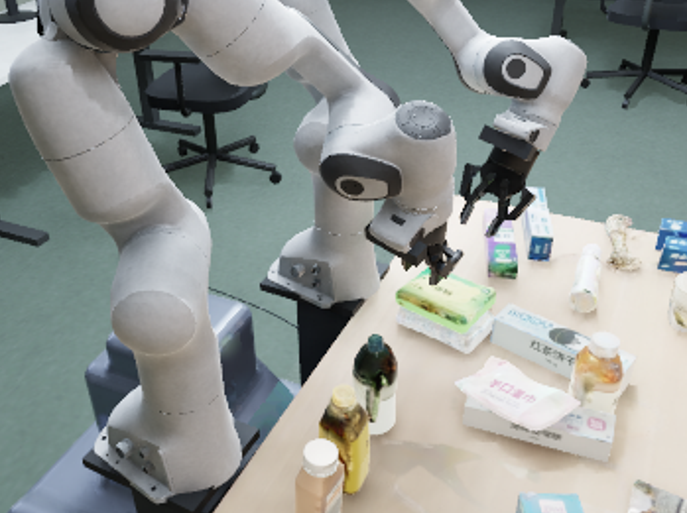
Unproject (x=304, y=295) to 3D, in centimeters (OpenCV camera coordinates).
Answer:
(-7.6, 7.5, 140.3)

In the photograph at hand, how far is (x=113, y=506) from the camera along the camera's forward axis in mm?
1442

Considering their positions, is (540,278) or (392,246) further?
(540,278)

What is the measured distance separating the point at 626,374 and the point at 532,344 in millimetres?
150

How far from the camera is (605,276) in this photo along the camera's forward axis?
1485 millimetres

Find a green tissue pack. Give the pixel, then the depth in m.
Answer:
[459,313], 1.256 m

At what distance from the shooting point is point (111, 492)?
1461mm

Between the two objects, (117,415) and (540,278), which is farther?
(540,278)

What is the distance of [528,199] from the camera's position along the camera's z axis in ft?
4.187

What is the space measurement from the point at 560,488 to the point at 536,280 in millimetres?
512

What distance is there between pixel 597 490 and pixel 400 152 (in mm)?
548

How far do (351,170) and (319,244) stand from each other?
42.8 centimetres

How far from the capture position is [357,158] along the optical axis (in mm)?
946

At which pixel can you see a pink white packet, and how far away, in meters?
(536, 401), 1.096 meters

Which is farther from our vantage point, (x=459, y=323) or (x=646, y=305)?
(x=646, y=305)

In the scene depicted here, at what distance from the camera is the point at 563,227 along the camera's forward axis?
1.644m

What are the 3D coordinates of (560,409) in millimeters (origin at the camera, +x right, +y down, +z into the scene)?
(308, 219, 1074)

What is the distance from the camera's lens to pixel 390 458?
1.092 meters

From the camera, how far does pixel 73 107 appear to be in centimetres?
72.7
